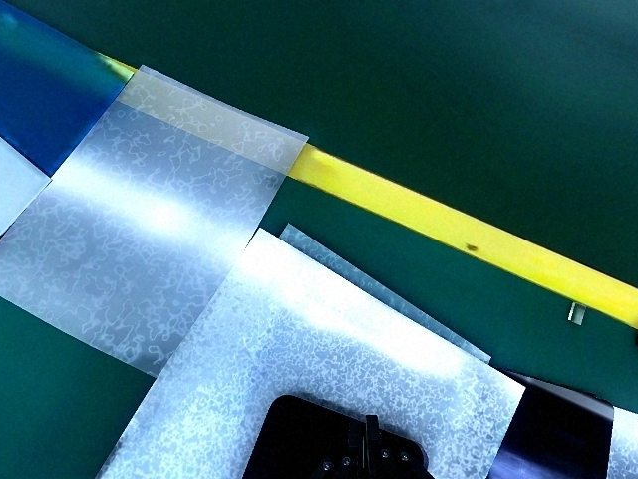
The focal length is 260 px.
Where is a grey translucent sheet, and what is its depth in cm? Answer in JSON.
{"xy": [134, 297], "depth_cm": 23.3}
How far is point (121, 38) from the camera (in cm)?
27.6
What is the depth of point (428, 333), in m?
0.213
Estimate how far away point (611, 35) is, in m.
0.304
